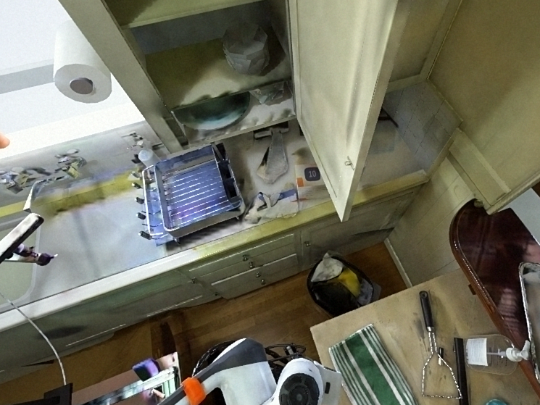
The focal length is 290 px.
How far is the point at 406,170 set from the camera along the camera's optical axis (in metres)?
1.229

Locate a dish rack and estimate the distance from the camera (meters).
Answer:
(237, 211), 1.149 meters

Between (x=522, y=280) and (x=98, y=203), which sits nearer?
(x=522, y=280)

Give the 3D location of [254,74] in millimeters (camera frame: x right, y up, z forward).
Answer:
(-39, 392, 875)

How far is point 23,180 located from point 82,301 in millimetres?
565

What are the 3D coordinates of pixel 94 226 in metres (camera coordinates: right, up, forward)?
(-0.704, -0.092, 1.301)

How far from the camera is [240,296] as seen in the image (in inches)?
77.24

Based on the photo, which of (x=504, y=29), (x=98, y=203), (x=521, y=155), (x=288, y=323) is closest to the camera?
(x=504, y=29)

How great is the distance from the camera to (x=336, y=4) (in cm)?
41.4

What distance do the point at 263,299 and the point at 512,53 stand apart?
68.97 inches

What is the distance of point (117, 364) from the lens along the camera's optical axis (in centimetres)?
189.7

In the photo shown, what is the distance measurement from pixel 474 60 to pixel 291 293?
5.245ft

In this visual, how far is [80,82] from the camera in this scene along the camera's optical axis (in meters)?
0.790

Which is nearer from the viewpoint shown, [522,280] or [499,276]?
[522,280]

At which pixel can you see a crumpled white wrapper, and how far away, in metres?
(288, 204), 1.207 metres

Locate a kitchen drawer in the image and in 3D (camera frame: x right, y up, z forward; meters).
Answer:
[267,248], at (0.000, -0.202, 1.334)

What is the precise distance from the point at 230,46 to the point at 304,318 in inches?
62.17

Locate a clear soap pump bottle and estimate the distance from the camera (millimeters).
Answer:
[479, 351], 809 millimeters

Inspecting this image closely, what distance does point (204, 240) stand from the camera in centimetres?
121.0

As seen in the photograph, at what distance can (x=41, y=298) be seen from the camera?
1194 mm

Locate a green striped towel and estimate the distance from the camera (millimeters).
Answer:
[368, 392], 901 millimeters

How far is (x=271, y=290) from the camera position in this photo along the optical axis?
76.72 inches
